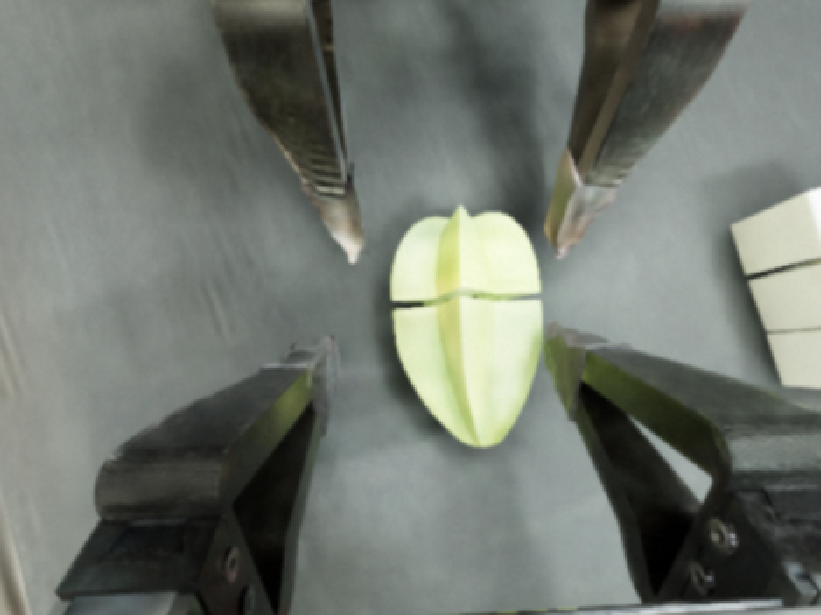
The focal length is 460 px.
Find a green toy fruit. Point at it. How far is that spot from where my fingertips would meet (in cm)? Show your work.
Where the fingertips would meet: pixel (439, 339), depth ≈ 15.1 cm
Green toy fruit: pixel (480, 342), depth ≈ 14.3 cm
Ahead = object depth − fingertip depth = 14.3 − 15.1 = -0.8 cm
Right of the fingertips ≈ 1.2 cm
Down from the fingertips ≈ 0.1 cm
Straight-line distance = √(ahead² + right² + down²) = √((-0.8)² + 1.2² + 0.1²) = 1.4 cm
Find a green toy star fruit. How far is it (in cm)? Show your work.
Pixel: (470, 261)
Opposite edges: (394, 259), (532, 249)
Span in pixels = √((532 − 394)² + (259 − 249)²) = 138 px
True span ≈ 4.6 cm
Distance from the camera = focal length × true span ÷ span in pixels = 460 × 4.6 ÷ 138 = 15.3 cm
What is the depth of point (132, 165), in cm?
18.3
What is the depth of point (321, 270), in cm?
18.1
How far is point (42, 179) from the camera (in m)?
0.18
